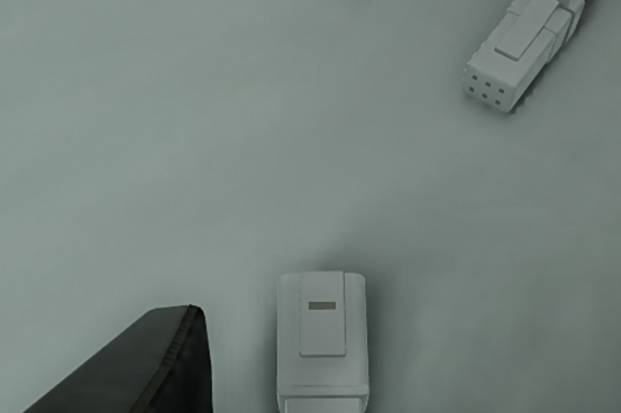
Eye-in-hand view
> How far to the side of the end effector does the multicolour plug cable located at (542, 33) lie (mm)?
18 mm to the right
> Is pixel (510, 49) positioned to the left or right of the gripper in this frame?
right
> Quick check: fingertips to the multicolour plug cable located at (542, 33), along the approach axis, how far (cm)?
5.1 cm
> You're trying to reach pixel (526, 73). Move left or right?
right
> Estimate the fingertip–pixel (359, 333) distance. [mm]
13 mm
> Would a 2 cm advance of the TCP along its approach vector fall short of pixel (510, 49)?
yes
